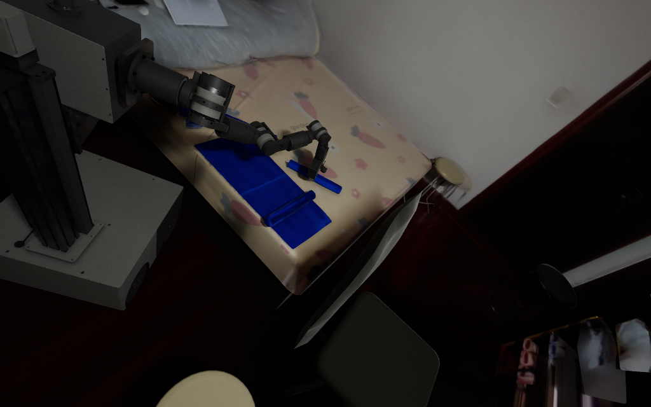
Q: distance camera the dark grey chair at [390, 357]
A: ~1.27 m
Q: Less than 1 m between the lens and the surface at [439, 161]?
A: no
Q: closer to camera: the dark grey round stool at [555, 291] or the rolled blue towel at [285, 210]?
A: the rolled blue towel
Q: What's the range from the camera to the beige round stool at [450, 175]?
A: ~2.44 m
Q: How much further from the lens than the surface at [239, 30] is the surface at [418, 211]?
A: ~0.88 m
